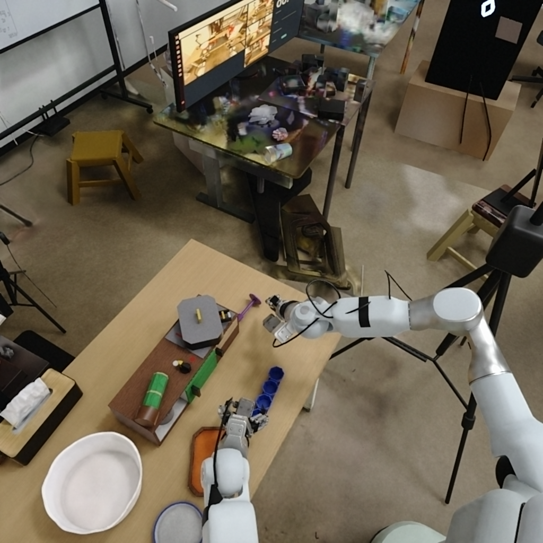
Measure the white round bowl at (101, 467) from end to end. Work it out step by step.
Actual span ~ 22.6 cm
Edges: (82, 438), (103, 530)
Span in the image = sqrt((103 - 82)**2 + (530 - 438)**2) = 94 px
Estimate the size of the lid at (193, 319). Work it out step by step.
Actual span ~ 11.6 cm
Edges: (179, 323), (218, 314)
Span in the image = sqrt((218 - 179)**2 + (323 - 314)**2) = 40 px
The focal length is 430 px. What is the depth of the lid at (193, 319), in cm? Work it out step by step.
Depth = focal length * actual span / span in the image = 430 * 11.6 / 40 = 124.7 cm
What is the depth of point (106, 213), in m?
2.786
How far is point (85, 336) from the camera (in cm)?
223.1
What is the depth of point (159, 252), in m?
2.599
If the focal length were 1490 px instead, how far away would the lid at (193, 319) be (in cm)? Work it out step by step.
Depth = focal length * actual span / span in the image = 1490 * 11.6 / 40 = 432.1 cm
